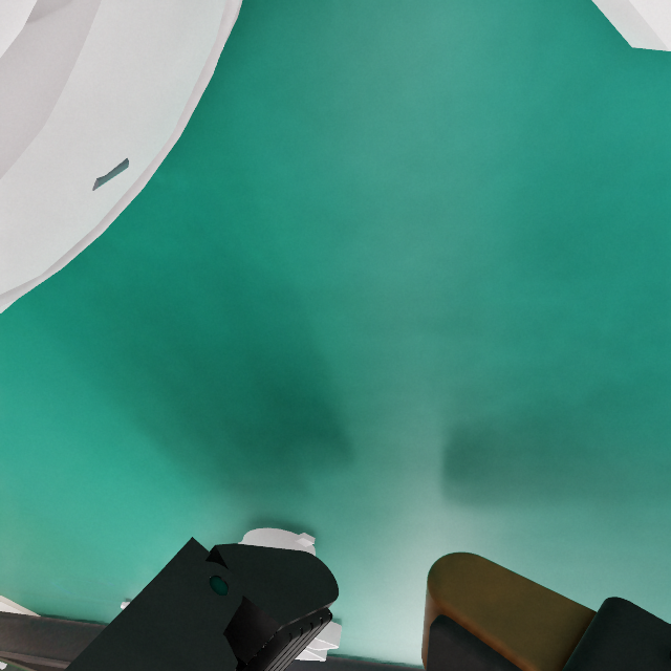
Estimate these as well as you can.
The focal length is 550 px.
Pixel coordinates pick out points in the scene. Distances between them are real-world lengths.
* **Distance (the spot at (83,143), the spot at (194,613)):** 8.4 cm
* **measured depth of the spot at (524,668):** 9.2 cm
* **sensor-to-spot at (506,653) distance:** 9.4 cm
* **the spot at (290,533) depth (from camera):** 15.6 cm
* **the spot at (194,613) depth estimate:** 8.4 cm
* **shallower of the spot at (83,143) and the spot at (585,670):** the spot at (83,143)
